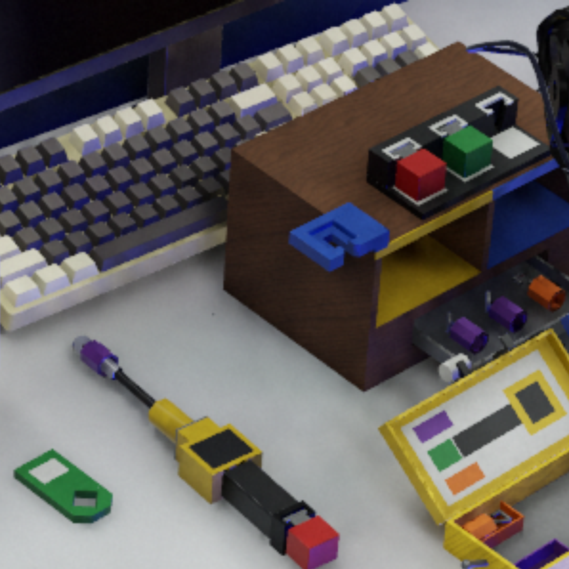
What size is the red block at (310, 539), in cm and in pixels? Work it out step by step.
True span ~ 3.9 cm
Edges: (297, 512), (323, 564)
Span in pixels = sqrt((323 - 297)**2 + (564 - 512)**2) = 58 px
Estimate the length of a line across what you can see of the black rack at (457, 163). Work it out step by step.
True span ~ 6.3 cm
Edges: (434, 116), (473, 194)
Span in pixels = sqrt((473 - 434)**2 + (194 - 116)**2) = 87 px
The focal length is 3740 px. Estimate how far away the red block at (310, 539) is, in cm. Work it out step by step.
Distance from the camera = focal length * true span / span in pixels = 3740 * 3.9 / 58 = 251.5 cm
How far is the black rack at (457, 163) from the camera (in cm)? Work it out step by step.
Distance from the camera = focal length * true span / span in pixels = 3740 * 6.3 / 87 = 270.8 cm
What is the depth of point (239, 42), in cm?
285.1
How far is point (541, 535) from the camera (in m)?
2.456
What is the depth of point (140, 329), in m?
2.601
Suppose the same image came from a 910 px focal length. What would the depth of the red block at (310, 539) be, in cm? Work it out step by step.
Distance from the camera = focal length * true span / span in pixels = 910 * 3.9 / 58 = 61.2 cm
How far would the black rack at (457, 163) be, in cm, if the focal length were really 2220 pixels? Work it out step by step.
Distance from the camera = focal length * true span / span in pixels = 2220 * 6.3 / 87 = 160.8 cm
